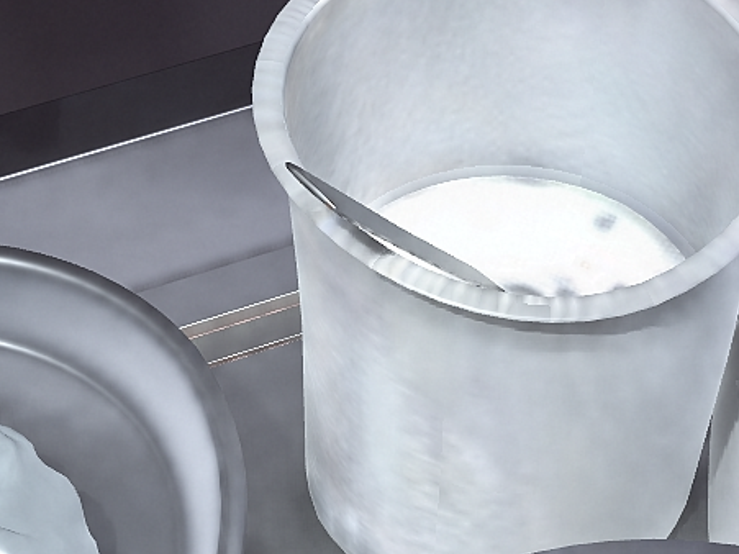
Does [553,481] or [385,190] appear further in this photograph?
[385,190]

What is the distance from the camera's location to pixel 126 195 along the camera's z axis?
947 millimetres

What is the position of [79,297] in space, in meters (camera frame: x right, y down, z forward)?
(-0.096, 0.007, 0.843)

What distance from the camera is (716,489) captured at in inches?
36.50

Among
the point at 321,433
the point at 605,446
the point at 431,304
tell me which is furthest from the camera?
the point at 321,433

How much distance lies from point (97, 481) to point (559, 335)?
0.165 meters

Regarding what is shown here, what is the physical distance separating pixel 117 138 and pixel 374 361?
0.169 m

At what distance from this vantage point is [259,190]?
976 millimetres

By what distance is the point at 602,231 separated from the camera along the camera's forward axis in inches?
36.28

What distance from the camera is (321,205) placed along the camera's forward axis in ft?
2.512

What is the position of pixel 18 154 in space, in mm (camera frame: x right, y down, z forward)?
(-127, -44, 921)

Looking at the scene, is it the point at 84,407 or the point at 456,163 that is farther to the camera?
the point at 456,163

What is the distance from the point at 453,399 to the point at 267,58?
123 mm

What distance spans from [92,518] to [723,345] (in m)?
0.214

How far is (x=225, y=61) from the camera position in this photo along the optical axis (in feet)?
3.130

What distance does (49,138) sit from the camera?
0.926 metres

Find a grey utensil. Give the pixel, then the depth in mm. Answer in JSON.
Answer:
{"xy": [443, 263], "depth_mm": 800}

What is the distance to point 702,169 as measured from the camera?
882 mm
